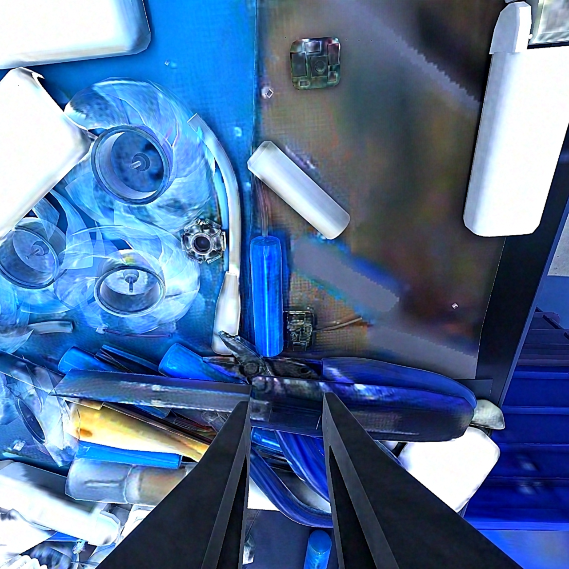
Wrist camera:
Which has the larger depth value, pixel (212, 476) or the small green circuit board at (322, 55)? Answer: The small green circuit board at (322, 55).
Tell me the distance from the camera to pixel (243, 380). Answer: 0.181m.
How far back from the lens is pixel (60, 61)? Answer: 0.118m.
Which object, pixel (27, 363) or pixel (18, 208), has more distance to the camera? Answer: Pixel (27, 363).
Report the depth value at pixel (189, 452). Answer: 0.180m.
